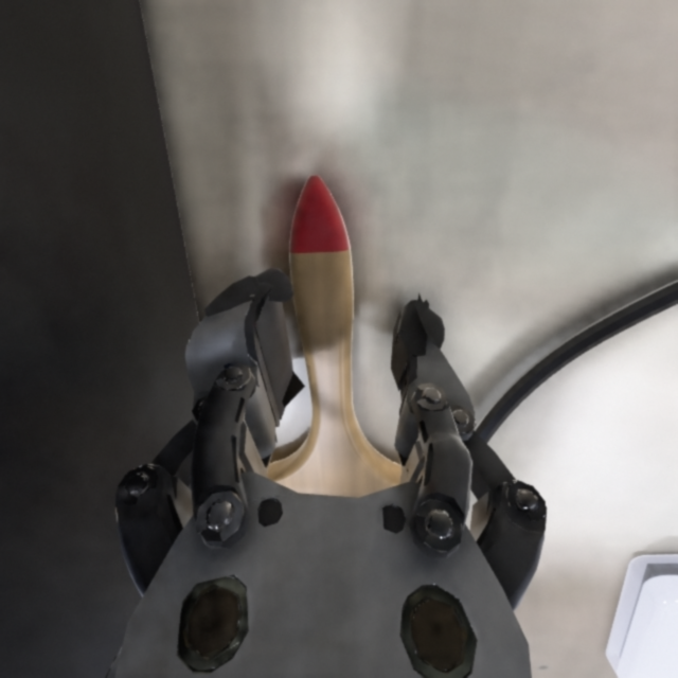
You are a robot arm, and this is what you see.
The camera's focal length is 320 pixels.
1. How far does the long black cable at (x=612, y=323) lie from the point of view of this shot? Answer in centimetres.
Approximately 11.7 centimetres.
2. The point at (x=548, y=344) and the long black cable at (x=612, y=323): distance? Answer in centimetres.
Approximately 2.3 centimetres.
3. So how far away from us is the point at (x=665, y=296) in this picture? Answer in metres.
Approximately 0.111 metres.
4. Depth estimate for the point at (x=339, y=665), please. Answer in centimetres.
Approximately 5.1 centimetres.
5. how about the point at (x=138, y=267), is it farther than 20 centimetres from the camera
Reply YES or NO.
NO.
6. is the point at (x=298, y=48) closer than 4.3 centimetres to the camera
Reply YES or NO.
NO.
